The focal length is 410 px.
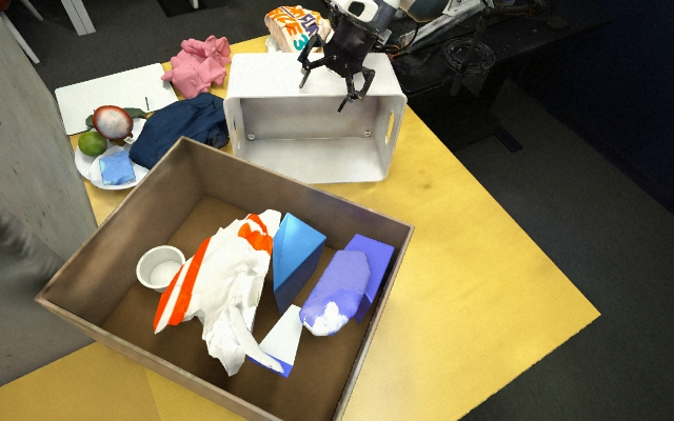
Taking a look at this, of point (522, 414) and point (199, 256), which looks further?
point (522, 414)

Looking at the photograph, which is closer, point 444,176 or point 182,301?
point 182,301

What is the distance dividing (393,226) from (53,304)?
53.5 centimetres

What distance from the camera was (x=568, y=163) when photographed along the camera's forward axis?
2173 millimetres

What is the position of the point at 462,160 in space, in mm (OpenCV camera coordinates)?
(660, -262, 2132)

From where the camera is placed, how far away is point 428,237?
39.37 inches

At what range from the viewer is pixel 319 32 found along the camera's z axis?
124.8 cm

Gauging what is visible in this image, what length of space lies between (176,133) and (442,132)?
139.7cm

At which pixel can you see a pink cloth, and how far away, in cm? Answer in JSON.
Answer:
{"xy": [212, 58], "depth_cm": 120.7}

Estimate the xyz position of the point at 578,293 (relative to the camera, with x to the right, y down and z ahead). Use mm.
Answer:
(563, 193, 947)

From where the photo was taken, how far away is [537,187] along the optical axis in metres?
2.066

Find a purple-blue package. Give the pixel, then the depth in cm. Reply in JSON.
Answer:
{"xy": [349, 267], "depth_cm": 65.6}

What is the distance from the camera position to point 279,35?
49.13 inches

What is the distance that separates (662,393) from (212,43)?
80.49 inches

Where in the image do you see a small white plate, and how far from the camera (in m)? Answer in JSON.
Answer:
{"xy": [140, 169], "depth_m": 1.025}

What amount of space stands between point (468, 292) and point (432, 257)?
112 mm

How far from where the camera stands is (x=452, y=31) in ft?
4.787

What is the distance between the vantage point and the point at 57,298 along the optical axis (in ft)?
2.042

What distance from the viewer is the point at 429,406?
0.790 metres

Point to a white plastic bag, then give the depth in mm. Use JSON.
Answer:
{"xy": [224, 256], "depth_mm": 695}

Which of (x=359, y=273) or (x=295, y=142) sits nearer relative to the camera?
(x=359, y=273)
